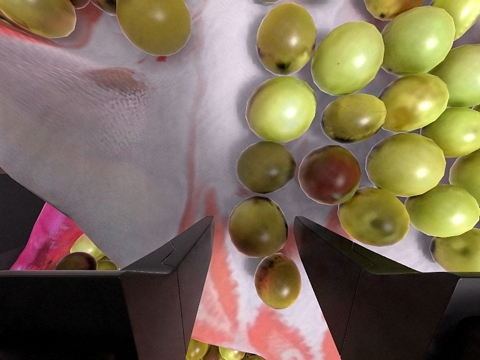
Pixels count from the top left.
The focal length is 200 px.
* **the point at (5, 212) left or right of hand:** left
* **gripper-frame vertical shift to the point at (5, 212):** 72 millimeters down
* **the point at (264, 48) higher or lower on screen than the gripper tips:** higher
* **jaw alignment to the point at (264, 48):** 4 millimeters right; 89 millimeters up
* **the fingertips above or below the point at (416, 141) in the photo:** below
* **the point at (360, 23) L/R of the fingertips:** right
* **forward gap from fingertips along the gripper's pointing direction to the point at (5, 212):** 159 millimeters
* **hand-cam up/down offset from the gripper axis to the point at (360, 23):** 98 millimeters up
